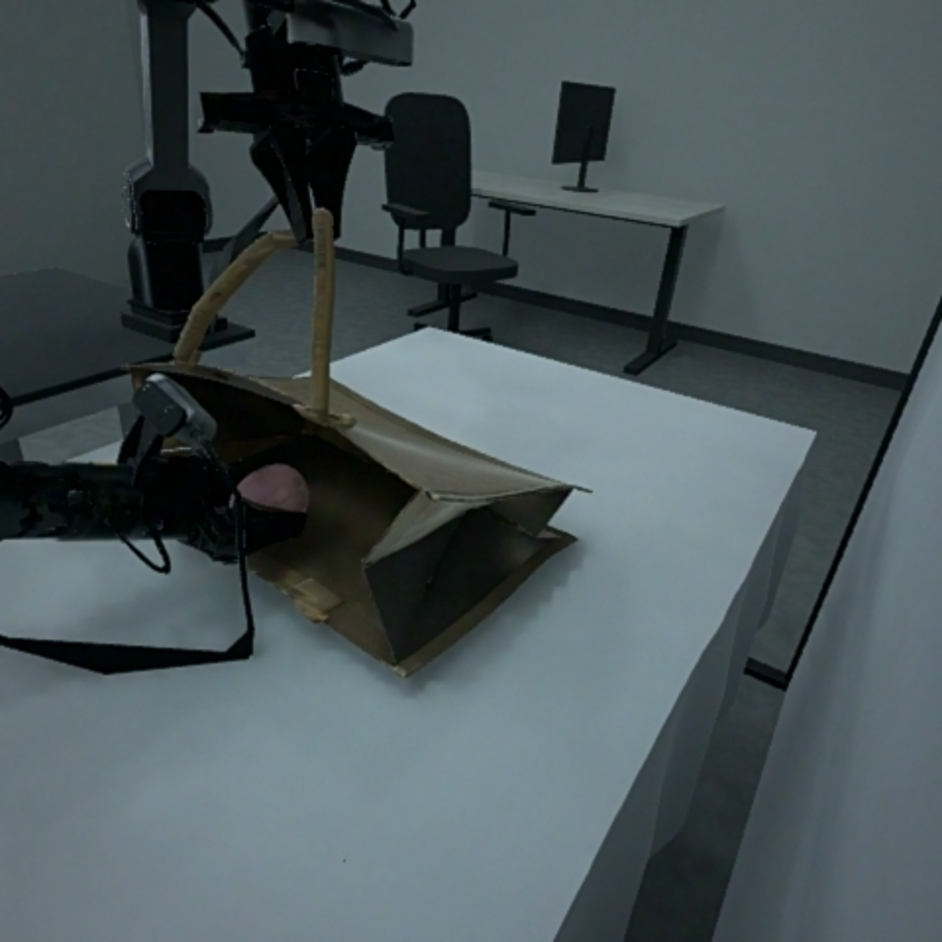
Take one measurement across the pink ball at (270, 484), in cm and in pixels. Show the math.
True size ≈ 5.9 cm
Opposite edges: (243, 479), (307, 491)
Size in the image = sqrt((307 - 243)^2 + (491 - 479)^2) = 65 px
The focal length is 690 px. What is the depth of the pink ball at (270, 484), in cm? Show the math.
Depth = focal length * true size / size in the image = 690 * 5.9 / 65 = 62.6 cm
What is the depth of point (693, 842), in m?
1.213
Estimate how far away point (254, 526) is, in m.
0.552
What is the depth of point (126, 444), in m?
0.515
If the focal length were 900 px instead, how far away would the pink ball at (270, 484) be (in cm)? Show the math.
Depth = focal length * true size / size in the image = 900 * 5.9 / 65 = 81.7 cm
